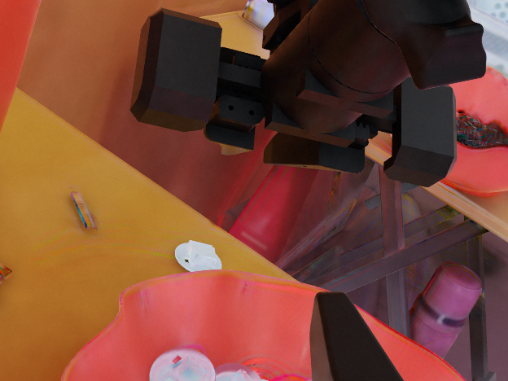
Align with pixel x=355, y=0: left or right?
Right, I think.
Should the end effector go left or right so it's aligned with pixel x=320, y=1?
Right, I think.
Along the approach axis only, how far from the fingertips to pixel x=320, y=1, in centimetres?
29.5 cm ahead.
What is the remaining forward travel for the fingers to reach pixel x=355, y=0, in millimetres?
262 mm forward.
